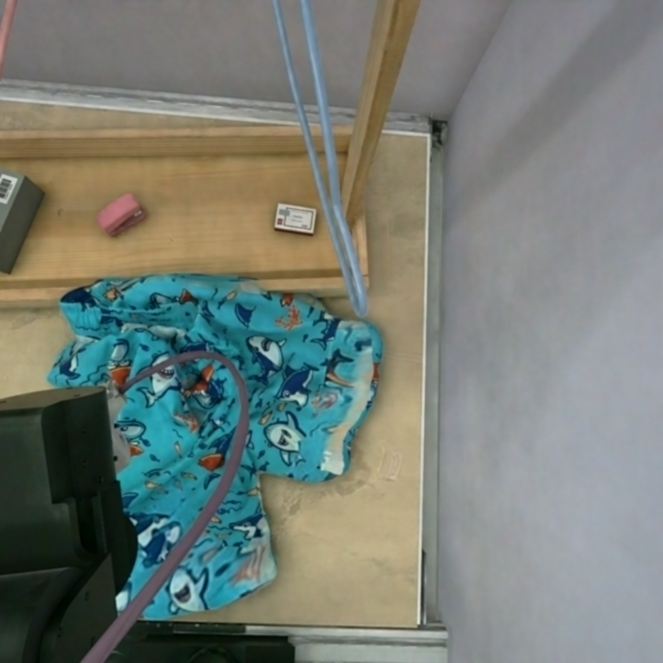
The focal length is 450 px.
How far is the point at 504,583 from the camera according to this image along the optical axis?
43.8 cm

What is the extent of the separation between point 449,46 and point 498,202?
0.23m

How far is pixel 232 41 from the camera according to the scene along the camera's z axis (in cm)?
58.9

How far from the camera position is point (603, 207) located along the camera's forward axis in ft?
1.06

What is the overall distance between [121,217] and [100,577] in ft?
1.65

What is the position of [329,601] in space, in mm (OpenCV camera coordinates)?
(-3, 354, 583)

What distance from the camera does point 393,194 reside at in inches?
26.63

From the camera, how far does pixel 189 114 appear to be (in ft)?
2.22

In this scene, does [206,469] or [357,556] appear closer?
[206,469]

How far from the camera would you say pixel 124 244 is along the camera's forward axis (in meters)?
0.63

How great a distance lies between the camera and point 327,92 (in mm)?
676

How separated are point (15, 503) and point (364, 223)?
49.8 cm

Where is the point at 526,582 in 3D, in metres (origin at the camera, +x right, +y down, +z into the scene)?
(0.173, 0.223, 0.396)

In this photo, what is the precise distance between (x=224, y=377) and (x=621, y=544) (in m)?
0.43

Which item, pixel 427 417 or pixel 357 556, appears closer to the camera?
pixel 357 556

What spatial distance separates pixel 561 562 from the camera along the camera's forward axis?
346 millimetres

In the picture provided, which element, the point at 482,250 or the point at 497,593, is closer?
the point at 497,593

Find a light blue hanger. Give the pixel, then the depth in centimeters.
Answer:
(306, 13), 20.7 centimeters
